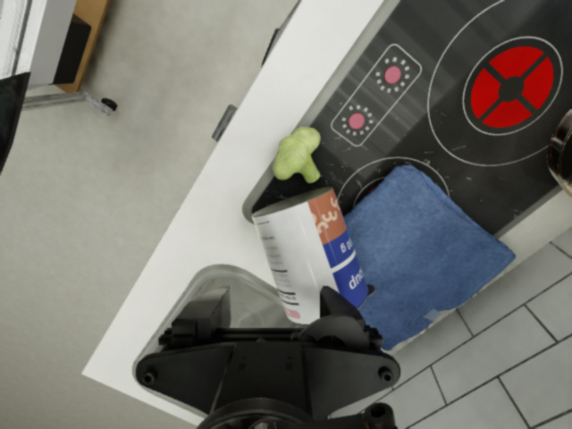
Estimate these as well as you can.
Question: I need to know which is nearer the camera, the green vegetable @ 291,157 or the spot at pixel 287,191.
A: the spot at pixel 287,191
B: the green vegetable @ 291,157
Answer: B

Question: Which one is closer to the lens, the spot at pixel 406,197 or the spot at pixel 143,97, in this image?
A: the spot at pixel 143,97
B: the spot at pixel 406,197
Answer: B

Question: Distance from camera to the spot at pixel 566,65: does it exceed 35 centimeters?
A: No
B: Yes
Answer: A

Question: Tell me the distance from the viewpoint to the spot at pixel 390,226.
A: 23 centimeters
B: 36 centimeters
Answer: A

Question: In this picture, how far from the camera is the spot at pixel 46,256?
A: 118 centimeters
B: 54 centimeters
Answer: A

Question: What's the depth to the spot at pixel 201,62?
A: 82 centimeters
B: 39 centimeters
Answer: A

